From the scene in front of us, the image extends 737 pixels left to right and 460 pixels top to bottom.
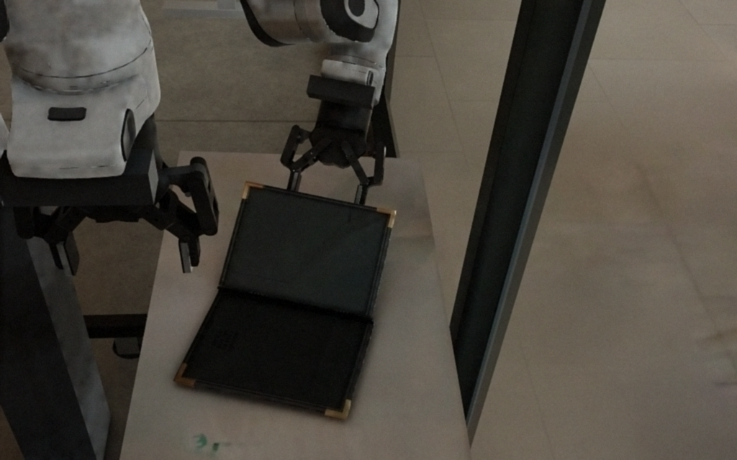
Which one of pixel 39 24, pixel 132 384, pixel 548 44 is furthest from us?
pixel 132 384

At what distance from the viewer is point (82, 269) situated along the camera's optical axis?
6.751 ft

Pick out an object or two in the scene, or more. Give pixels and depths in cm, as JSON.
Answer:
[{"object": "black diary", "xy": [304, 323], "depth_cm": 101.7}]

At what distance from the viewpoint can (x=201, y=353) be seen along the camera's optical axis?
0.971 meters

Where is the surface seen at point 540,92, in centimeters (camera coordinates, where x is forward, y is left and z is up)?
(95.5, -21.3, 17.0)

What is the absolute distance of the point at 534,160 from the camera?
1030 mm

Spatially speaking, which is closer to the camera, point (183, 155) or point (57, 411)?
point (183, 155)

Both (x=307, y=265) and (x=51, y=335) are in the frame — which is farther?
(x=51, y=335)

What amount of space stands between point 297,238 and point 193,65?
76.57 inches

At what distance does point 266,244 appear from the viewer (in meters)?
1.060

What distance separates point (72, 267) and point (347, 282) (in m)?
0.477

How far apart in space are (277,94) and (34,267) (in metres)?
1.617

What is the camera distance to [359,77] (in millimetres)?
1029

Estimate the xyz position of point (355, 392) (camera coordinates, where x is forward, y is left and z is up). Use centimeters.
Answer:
(95.4, 1.6, -20.0)

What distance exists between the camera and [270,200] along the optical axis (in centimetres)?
107.7

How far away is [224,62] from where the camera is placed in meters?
2.853

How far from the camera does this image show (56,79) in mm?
457

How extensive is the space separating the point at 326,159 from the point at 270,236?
0.136 m
